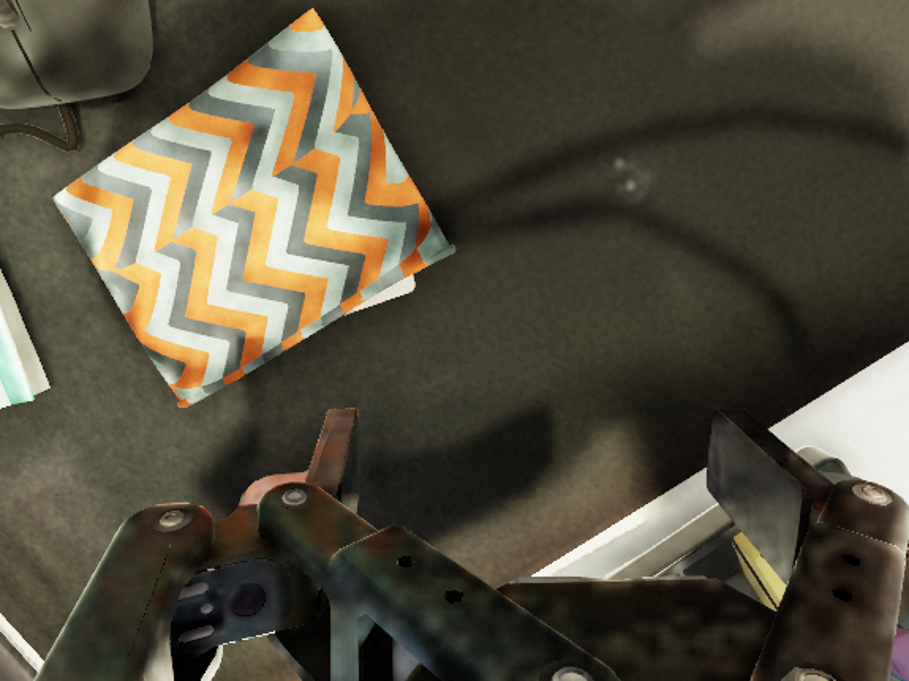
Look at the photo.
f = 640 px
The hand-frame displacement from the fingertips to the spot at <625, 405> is 1.6 inches to the right, 0.5 inches down and 1.5 inches forward.
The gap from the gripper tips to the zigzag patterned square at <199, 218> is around 4.5 inches.
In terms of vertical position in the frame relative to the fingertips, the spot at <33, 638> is further down.
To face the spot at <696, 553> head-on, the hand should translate 2.4 inches to the right and 2.2 inches down.
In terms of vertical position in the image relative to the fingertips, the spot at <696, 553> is further down.
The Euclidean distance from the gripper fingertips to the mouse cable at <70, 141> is 6.4 inches.
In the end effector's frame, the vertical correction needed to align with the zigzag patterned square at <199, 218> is 2.0 inches up.
